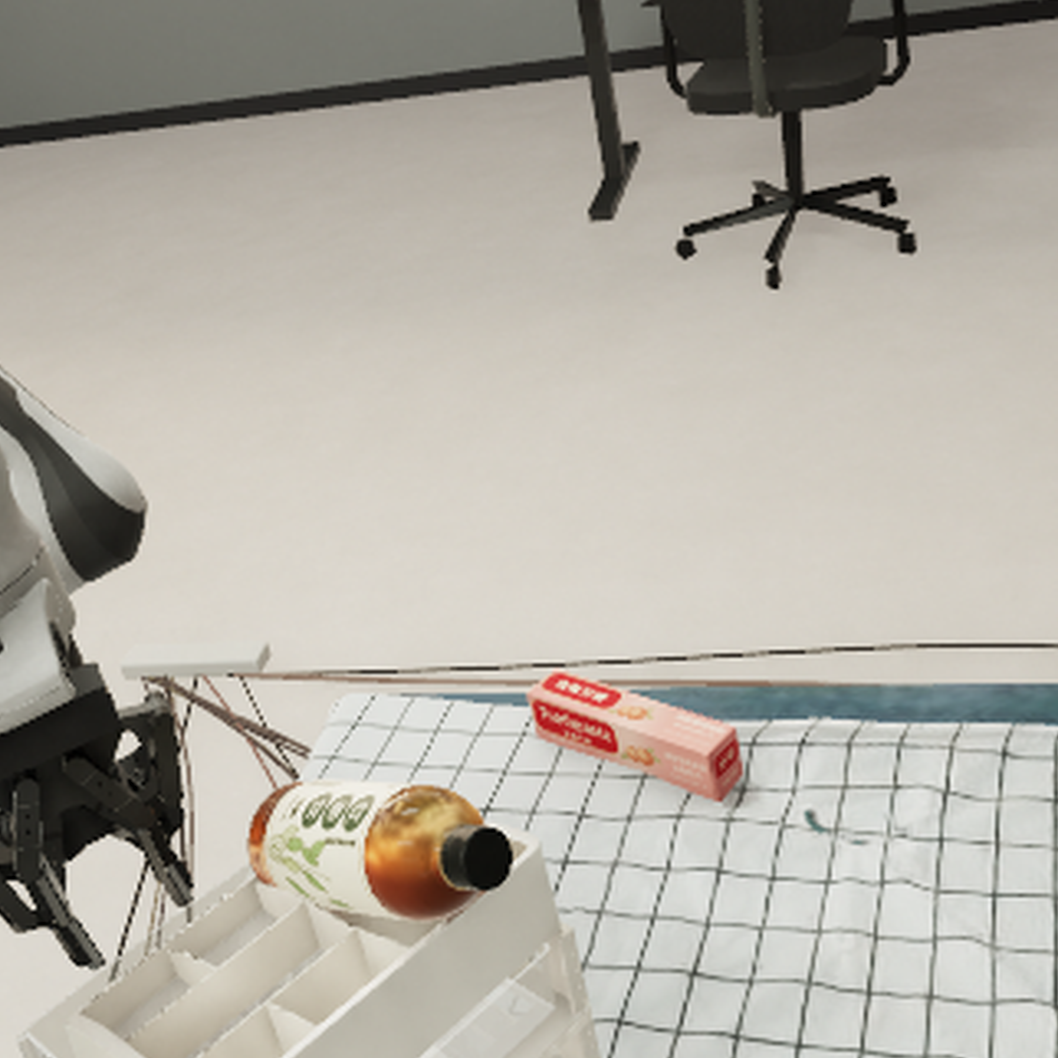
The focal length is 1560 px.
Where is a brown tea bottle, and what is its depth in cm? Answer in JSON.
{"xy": [303, 846], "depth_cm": 80.4}
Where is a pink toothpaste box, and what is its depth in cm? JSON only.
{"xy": [648, 737], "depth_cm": 118.8}
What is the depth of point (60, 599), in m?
0.765
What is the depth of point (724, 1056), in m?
0.966
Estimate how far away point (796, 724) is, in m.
1.237
